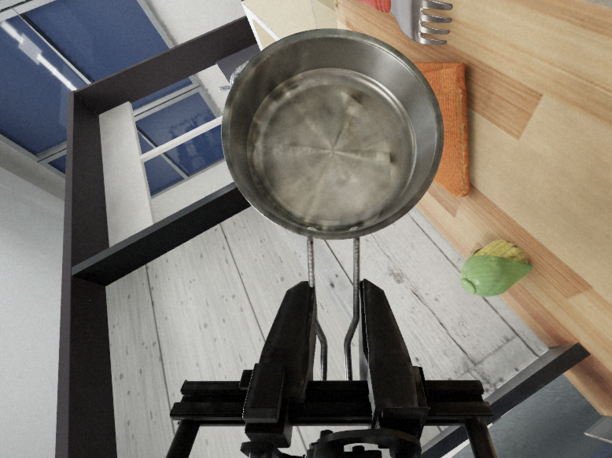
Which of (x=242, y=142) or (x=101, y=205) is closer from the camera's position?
(x=242, y=142)

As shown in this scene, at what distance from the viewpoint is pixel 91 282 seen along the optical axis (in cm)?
37.7

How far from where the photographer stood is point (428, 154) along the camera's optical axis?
4.61 inches

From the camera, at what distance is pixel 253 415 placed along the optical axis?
3.20 inches

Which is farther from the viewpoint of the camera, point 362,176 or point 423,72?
point 423,72

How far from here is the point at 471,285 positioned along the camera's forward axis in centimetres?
18.9

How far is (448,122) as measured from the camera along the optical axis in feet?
0.57

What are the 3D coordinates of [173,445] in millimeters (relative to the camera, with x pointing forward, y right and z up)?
(88, -36, -62)

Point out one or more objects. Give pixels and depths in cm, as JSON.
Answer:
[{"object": "silver metal pot", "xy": [312, 113], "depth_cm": 14.4}]

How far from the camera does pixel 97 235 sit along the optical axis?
17.03 inches

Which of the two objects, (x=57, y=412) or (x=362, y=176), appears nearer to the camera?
(x=362, y=176)

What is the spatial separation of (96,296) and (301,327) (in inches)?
14.43

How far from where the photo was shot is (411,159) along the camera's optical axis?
135mm

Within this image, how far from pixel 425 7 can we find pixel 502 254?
172mm

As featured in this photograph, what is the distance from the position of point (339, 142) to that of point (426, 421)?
0.12 meters

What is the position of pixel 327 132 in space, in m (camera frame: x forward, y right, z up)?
(0.143, 0.014, 0.054)

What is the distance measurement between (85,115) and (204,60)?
26.2 cm

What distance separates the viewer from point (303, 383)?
8.8 cm
